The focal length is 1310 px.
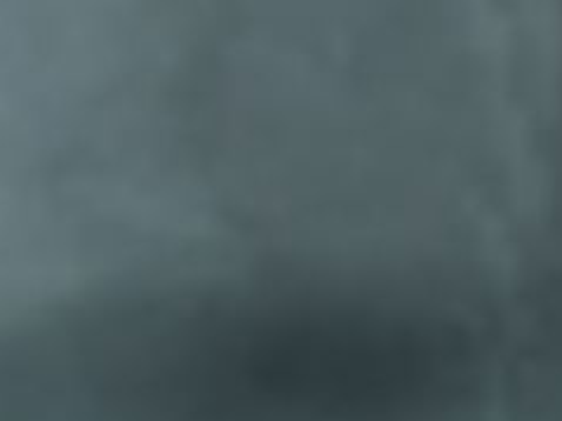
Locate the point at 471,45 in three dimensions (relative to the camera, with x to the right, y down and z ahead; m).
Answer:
(0.014, -0.012, 0.100)

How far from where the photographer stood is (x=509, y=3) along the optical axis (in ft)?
0.326

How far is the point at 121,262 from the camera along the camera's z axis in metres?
0.101

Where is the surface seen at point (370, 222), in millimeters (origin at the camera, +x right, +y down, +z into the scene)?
(7, 1, 100)

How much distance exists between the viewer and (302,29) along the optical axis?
0.100 m

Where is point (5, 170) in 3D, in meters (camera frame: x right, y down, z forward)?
(-0.022, -0.003, 0.101)

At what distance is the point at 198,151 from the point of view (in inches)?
3.95

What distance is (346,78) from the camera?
0.328 feet

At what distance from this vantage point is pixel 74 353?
0.334ft

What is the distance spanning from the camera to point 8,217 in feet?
0.332

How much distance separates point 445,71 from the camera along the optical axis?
0.100 metres

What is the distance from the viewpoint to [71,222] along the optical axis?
0.101m
